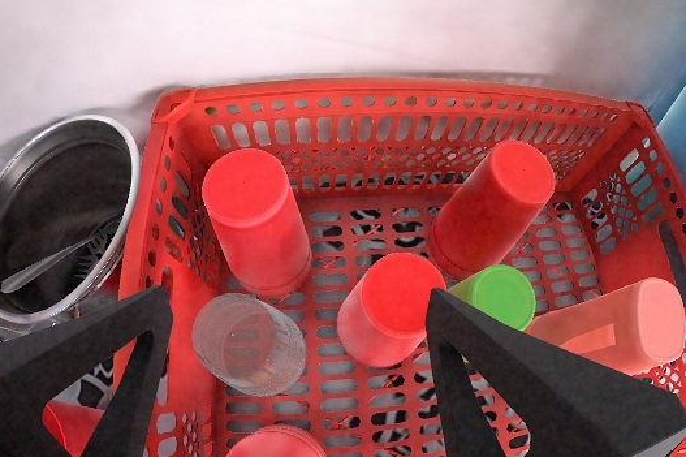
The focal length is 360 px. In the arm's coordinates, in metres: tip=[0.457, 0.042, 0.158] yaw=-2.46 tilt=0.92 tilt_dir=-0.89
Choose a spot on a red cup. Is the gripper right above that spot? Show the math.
Red cup: at (387, 306)
Where the gripper would land: (314, 359)
Error right in the image ~ 0.045 m
Error up in the image ~ 0.022 m
Image right, in the arm's axes = (cos(yaw), sin(yaw)) = (cos(-2.46), sin(-2.46)) = (-0.777, -0.630)
Image up, in the arm's axes = (-sin(yaw), cos(yaw)) = (0.630, -0.777)
Move = error right * image right + error up * image up = 0.045 * (-0.777, -0.630) + 0.022 * (0.630, -0.777) = (-0.021, -0.045) m
Goal = tip + move = (0.457, 0.042) + (-0.021, -0.045) = (0.436, -0.003) m
Length of the move = sqrt((-0.021)**2 + (-0.045)**2) = 0.050 m
Lined up (within 0.02 m)? 0.050 >= 0.02, so no
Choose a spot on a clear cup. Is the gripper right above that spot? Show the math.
Clear cup: at (254, 343)
Where the gripper would land: (314, 359)
Error right in the image ~ -0.029 m
Error up in the image ~ -0.001 m
Image right, in the arm's axes = (cos(yaw), sin(yaw)) = (cos(-2.46), sin(-2.46)) = (-0.777, -0.630)
Image up, in the arm's axes = (-sin(yaw), cos(yaw)) = (0.630, -0.777)
Move = error right * image right + error up * image up = -0.029 * (-0.777, -0.630) + (-0.001) * (0.630, -0.777) = (0.022, 0.019) m
Goal = tip + move = (0.457, 0.042) + (0.022, 0.019) = (0.479, 0.061) m
Length of the move = sqrt(0.022**2 + 0.019**2) = 0.029 m
Lined up (within 0.02 m)? 0.029 >= 0.02, so no
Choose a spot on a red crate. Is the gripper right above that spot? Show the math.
Red crate: at (175, 111)
Where the gripper would land: (314, 359)
Error right in the image ~ -0.092 m
Error up in the image ~ 0.139 m
Image right, in the arm's axes = (cos(yaw), sin(yaw)) = (cos(-2.46), sin(-2.46)) = (-0.777, -0.630)
Image up, in the arm's axes = (-sin(yaw), cos(yaw)) = (0.630, -0.777)
Move = error right * image right + error up * image up = -0.092 * (-0.777, -0.630) + 0.139 * (0.630, -0.777) = (0.159, -0.050) m
Goal = tip + move = (0.457, 0.042) + (0.159, -0.050) = (0.616, -0.008) m
Length of the move = sqrt(0.159**2 + (-0.050)**2) = 0.167 m
Lined up (within 0.02 m)? 0.167 >= 0.02, so no
